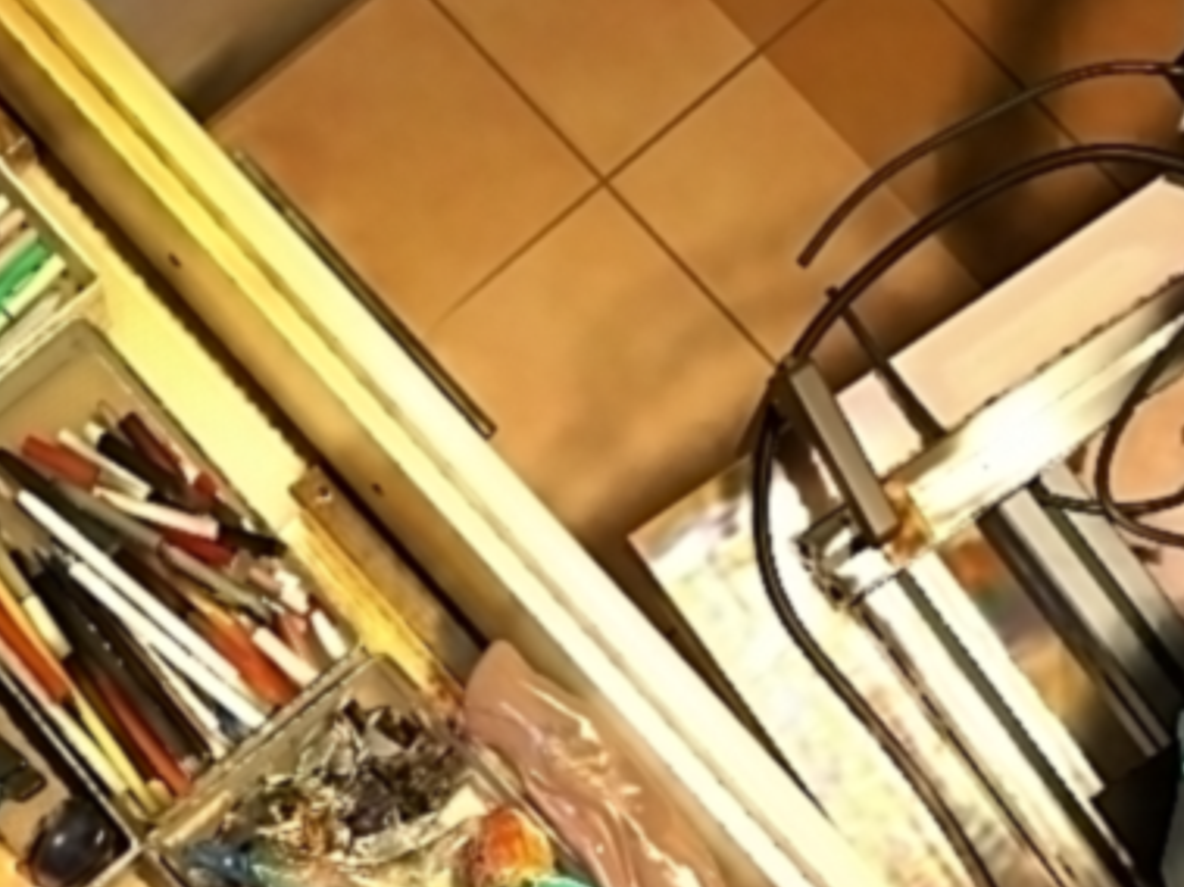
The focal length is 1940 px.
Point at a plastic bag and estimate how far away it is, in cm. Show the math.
Position in the image: (651, 882)
Edge pixels: (564, 843), (649, 776)
Size in pixels = sqrt((649 - 564)^2 + (843 - 776)^2) = 108 px
Real size ≈ 5.1 cm
Distance from the camera = focal length * real size / size in pixels = 1940 * 5.1 / 108 = 91.6 cm
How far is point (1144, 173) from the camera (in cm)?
180.2
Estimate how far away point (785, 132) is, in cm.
181.2
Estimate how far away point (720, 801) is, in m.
0.862
